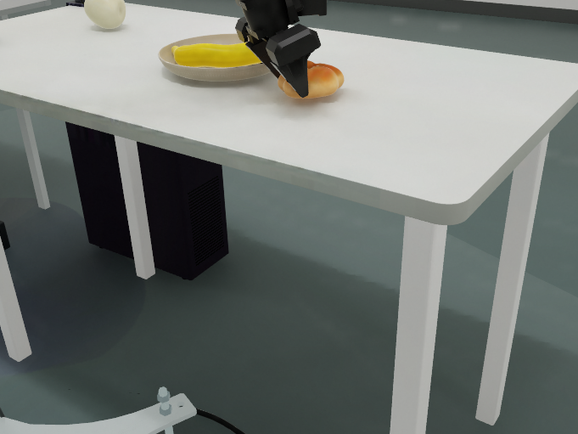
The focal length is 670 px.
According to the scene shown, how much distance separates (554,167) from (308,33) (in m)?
1.950

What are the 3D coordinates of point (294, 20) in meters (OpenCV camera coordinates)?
(0.007, -0.262, 0.901)

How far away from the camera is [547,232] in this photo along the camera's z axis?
2108 millimetres

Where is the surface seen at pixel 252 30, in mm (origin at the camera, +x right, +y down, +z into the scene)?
(-49, -250, 905)

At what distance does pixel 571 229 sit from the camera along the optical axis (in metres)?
2.118

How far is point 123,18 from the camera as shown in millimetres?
1385

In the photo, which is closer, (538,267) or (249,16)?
(249,16)

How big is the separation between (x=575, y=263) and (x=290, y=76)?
54.03 inches

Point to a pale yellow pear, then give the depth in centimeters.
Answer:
[109,3], 134.2 centimeters

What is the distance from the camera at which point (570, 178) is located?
2444mm

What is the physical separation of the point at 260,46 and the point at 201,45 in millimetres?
145

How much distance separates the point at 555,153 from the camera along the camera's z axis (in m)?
2.650

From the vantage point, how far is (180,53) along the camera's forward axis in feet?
3.548

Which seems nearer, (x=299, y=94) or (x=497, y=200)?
(x=299, y=94)

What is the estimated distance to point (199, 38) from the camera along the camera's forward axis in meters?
1.184

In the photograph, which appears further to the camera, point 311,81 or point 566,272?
point 566,272

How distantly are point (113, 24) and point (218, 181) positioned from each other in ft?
2.009

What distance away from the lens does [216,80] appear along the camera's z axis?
3.373 ft
